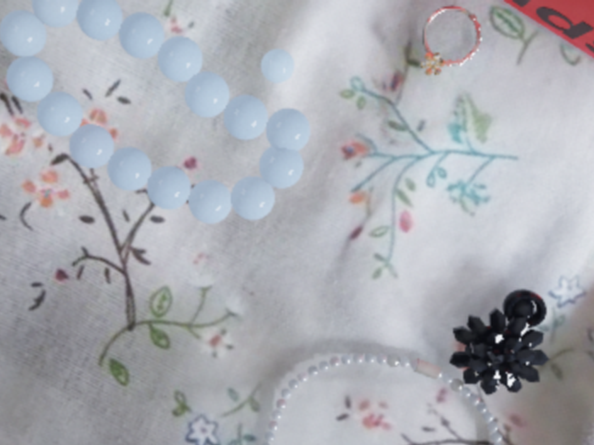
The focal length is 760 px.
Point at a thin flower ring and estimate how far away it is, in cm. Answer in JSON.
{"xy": [435, 61], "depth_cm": 18.9}
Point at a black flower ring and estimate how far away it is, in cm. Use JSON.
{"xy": [487, 362], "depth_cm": 19.1}
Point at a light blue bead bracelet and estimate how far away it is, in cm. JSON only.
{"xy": [175, 65], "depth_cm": 18.3}
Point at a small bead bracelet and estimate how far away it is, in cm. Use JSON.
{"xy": [437, 372], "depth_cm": 19.7}
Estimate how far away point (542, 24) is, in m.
0.19
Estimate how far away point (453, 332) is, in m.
0.20
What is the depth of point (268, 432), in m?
0.20
